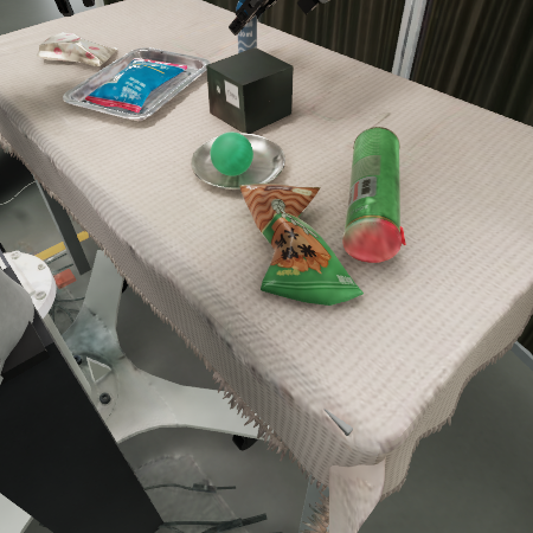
When the green chips can at [374, 197] and the blue snack package at [136, 75] are compared by distance to the camera, the closer is the green chips can.
As for the food package at [100, 55] and the dark box at [251, 103], the farther away is the food package.
The green ball at [237, 160] is approximately 0.060 m in width.
Measured from the camera, the snack bag at [290, 274] is 0.504 m away.
In camera coordinates, the green ball at [237, 160] has a depth of 0.628 m.
From the image, the width of the dark box at [251, 103] is estimated at 0.141 m.
